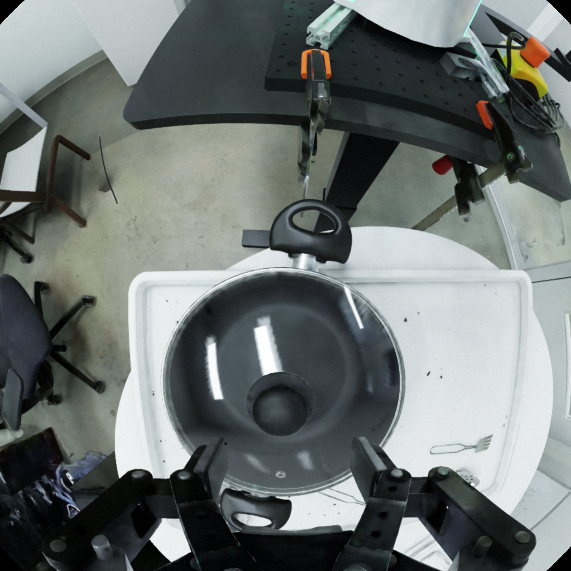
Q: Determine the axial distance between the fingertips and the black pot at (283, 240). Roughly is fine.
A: approximately 0.11 meters
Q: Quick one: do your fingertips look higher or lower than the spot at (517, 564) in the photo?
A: higher
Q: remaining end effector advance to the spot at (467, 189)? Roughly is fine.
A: approximately 0.11 meters
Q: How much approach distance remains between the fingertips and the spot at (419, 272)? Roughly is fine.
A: approximately 0.19 meters
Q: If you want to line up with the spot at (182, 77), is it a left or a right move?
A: left
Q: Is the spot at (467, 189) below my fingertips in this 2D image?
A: no
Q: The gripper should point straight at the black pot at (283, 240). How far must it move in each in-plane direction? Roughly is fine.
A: left 0.00 meters; up 0.14 meters
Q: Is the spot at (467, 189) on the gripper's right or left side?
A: right
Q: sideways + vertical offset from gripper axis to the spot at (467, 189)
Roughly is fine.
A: right 0.22 meters; up 0.22 meters
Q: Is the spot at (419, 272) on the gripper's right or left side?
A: right
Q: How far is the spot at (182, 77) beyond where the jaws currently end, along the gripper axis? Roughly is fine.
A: approximately 0.06 meters
